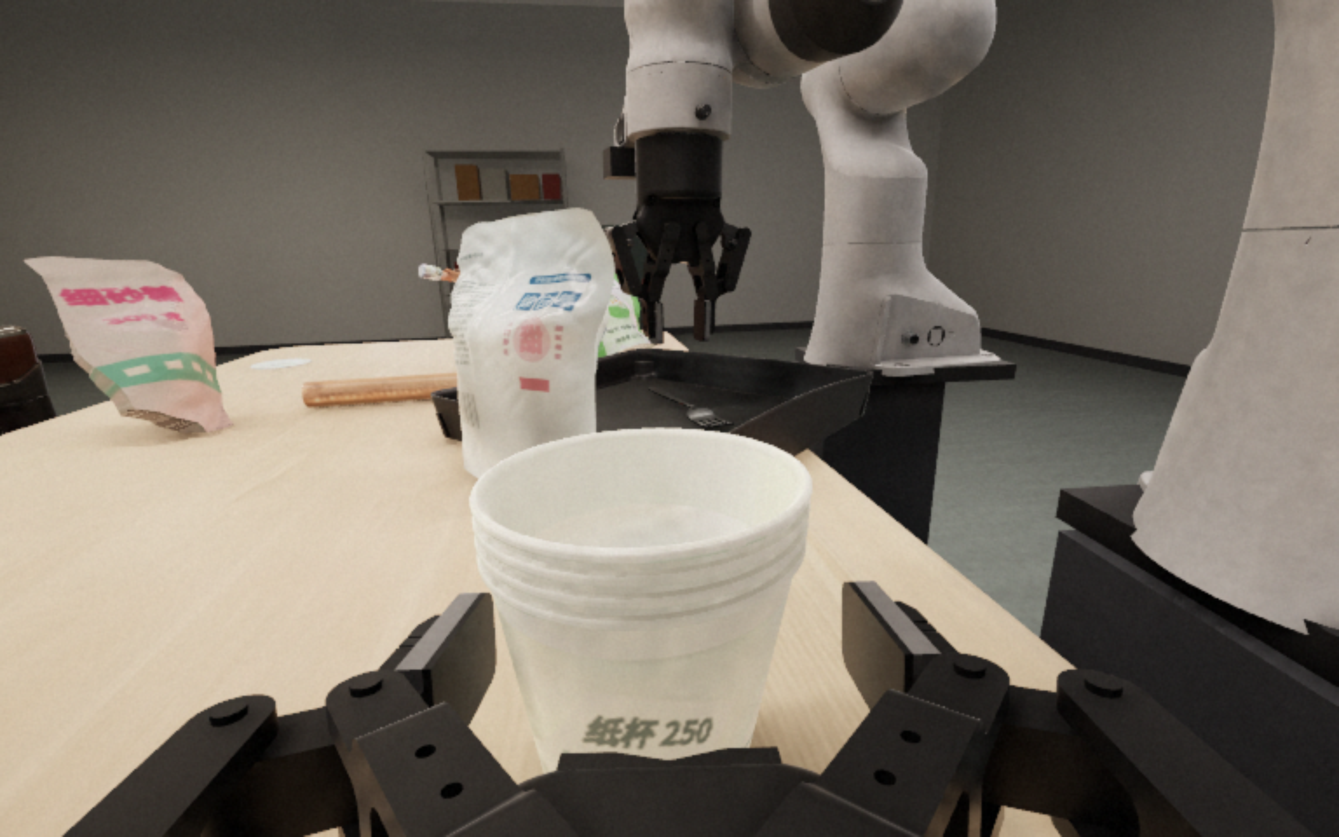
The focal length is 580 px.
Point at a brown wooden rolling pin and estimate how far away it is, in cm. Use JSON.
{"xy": [354, 393], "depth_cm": 59.4}
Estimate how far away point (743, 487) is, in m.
0.159
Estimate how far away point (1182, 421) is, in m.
0.269
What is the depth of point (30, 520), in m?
0.352
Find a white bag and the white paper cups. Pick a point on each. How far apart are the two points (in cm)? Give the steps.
White bag: pixel (513, 374), depth ≈ 32.8 cm
White paper cups: pixel (708, 529), depth ≈ 17.0 cm
Offset in the image plane ≈ 11.5 cm
Depth offset = 32.8 − 17.0 = 15.8 cm
Total distance = √(offset in the image plane² + depth offset²) = √(11.5² + 15.8²) = 19.5 cm
